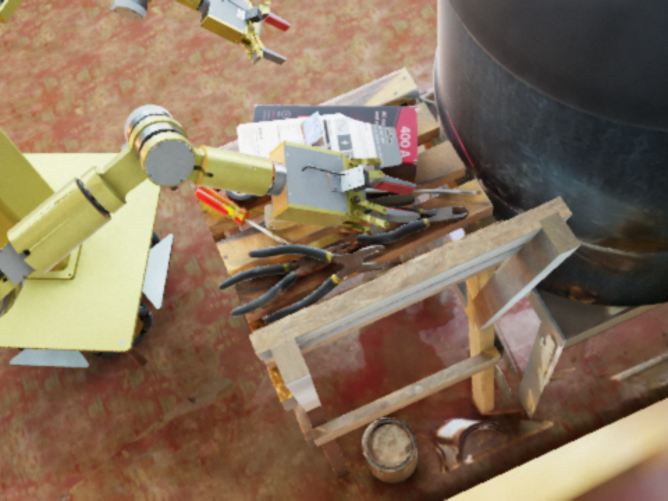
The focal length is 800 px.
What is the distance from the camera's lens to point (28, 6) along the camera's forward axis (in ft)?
8.477

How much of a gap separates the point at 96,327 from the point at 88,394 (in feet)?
1.034

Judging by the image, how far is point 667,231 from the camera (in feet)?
3.635

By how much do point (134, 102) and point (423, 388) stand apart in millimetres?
1342

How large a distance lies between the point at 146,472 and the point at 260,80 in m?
1.145

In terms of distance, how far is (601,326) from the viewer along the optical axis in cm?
136.1

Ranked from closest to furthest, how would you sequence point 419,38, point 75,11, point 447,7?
point 447,7 → point 419,38 → point 75,11

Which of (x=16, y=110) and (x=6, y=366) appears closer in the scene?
(x=6, y=366)

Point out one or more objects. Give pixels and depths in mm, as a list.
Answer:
- black-handled pliers [299, 266]: 1178 mm
- black pliers [355, 258]: 1157 mm
- black-handled diagonal cutters [448, 212]: 1185 mm

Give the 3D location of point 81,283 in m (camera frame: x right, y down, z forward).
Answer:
(-0.569, 0.074, 1.788)

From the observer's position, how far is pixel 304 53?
2361 millimetres

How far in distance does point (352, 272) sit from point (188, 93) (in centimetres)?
136.7

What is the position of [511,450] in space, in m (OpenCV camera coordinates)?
(0.394, 0.444, 1.798)

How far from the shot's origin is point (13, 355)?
6.697 ft

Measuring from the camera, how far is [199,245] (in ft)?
6.943

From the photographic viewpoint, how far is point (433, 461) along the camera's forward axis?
180.7cm

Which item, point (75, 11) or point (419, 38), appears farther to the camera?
point (75, 11)

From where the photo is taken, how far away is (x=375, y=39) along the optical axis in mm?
2351
